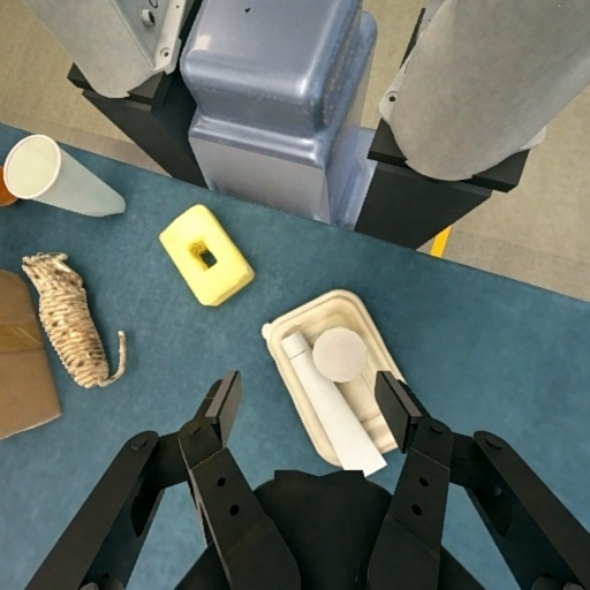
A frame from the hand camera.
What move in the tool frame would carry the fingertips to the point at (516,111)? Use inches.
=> 7.1 in right, then 7.6 in up, then 3.8 in forward
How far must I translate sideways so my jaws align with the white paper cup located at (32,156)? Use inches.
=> 12.5 in left
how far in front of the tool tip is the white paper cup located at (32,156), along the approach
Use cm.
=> About 16.5 cm
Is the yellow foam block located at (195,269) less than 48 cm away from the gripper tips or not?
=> Yes
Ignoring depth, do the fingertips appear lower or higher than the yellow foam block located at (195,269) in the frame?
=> Lower
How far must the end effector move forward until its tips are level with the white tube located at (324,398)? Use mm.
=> About 69 mm
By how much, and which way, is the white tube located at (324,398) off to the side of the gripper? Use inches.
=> 0.9 in right
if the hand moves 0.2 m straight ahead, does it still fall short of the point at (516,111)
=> No
